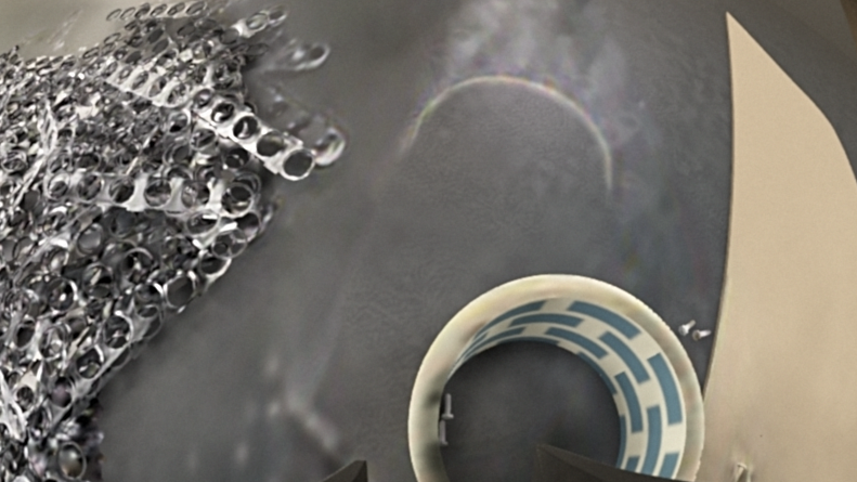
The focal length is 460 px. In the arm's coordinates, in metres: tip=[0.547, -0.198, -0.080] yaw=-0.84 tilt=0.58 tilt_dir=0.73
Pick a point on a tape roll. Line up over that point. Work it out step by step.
Tape roll: at (528, 307)
Where the gripper would land: (446, 475)
Offset right in the picture ≈ 0.028 m
Offset up in the picture ≈ 0.050 m
Picture right, in the arm's axes = (cos(yaw), sin(yaw)) = (cos(-0.84), sin(-0.84)) = (0.667, -0.745)
Picture up, in the arm's axes = (-sin(yaw), cos(yaw)) = (0.745, 0.667)
Move = offset right × picture right + offset up × picture up = 0.028 × (0.667, -0.745) + 0.050 × (0.745, 0.667) = (0.056, 0.012) m
Target = tip + move = (0.547, -0.198) + (0.056, 0.012) = (0.603, -0.186) m
Length of the move = √(0.056² + 0.012²) = 0.057 m
Lined up to begin with (within 0.02 m)? 0.057 ≥ 0.02, so no
